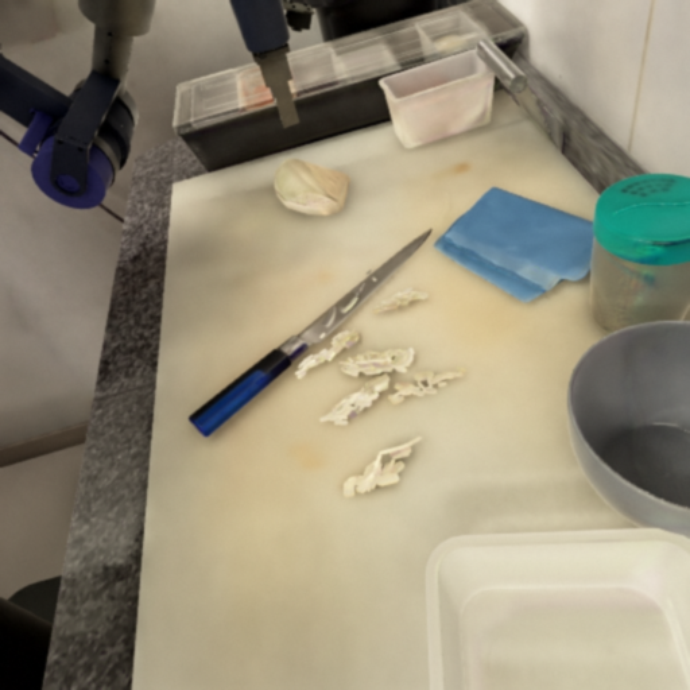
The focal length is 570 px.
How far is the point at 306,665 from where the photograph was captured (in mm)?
372

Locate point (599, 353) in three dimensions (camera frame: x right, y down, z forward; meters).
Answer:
(0.174, 0.006, 0.393)

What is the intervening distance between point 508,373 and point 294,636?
26.7cm

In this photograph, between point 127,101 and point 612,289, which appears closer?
point 612,289

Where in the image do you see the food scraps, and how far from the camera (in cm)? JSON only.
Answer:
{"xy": [380, 476], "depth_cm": 44.5}

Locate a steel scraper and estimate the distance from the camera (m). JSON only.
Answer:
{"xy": [526, 96], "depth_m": 0.699}

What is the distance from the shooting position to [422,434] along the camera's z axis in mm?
469

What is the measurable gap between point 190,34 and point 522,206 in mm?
787

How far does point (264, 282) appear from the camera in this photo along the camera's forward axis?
2.116 ft

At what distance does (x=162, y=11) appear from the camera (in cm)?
103.4

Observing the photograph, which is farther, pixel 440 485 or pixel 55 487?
pixel 55 487

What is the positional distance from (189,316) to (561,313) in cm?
38.5

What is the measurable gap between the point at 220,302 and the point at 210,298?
1.6cm

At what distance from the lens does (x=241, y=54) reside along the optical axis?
111.0 centimetres

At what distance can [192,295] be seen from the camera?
65.6 cm

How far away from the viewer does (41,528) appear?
1.609m

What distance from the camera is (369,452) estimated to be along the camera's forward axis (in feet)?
1.538

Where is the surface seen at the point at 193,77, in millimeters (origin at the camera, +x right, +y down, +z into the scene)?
(-297, -523, 1122)

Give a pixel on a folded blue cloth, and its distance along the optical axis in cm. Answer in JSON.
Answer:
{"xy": [530, 251], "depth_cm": 57.0}

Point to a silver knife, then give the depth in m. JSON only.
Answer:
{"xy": [295, 344], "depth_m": 0.551}
